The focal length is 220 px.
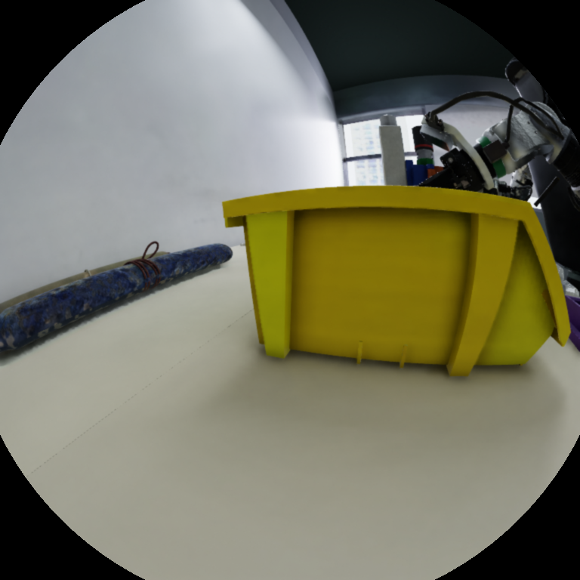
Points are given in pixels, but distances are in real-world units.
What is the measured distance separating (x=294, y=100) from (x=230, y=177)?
1.166m

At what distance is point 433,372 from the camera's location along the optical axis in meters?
0.086

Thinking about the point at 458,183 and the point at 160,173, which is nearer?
the point at 458,183

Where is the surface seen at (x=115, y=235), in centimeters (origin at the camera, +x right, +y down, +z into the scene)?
(-37.5, -11.8, 36.7)

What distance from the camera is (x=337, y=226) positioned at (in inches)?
3.40

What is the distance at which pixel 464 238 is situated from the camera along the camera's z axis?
0.220 ft

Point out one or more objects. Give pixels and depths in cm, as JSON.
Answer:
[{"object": "yellow bin", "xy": [404, 297], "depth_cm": 8.5}, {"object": "blue patterned cloth roll", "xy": [151, 275], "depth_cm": 24.2}]

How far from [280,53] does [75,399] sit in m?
1.967

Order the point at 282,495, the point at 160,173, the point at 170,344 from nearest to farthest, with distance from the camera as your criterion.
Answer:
the point at 282,495 < the point at 170,344 < the point at 160,173

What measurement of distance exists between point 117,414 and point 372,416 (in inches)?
4.18

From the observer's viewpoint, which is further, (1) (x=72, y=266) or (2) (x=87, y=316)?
(1) (x=72, y=266)

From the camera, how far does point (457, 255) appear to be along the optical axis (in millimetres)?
71

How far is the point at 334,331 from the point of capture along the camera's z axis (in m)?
0.103

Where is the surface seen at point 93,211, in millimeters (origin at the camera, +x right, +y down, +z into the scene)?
(-396, -158, 307)

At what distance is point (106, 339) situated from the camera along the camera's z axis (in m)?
0.132

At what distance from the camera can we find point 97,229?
1.060ft

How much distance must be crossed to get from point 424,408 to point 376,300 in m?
0.050

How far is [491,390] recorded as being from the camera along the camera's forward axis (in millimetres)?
63
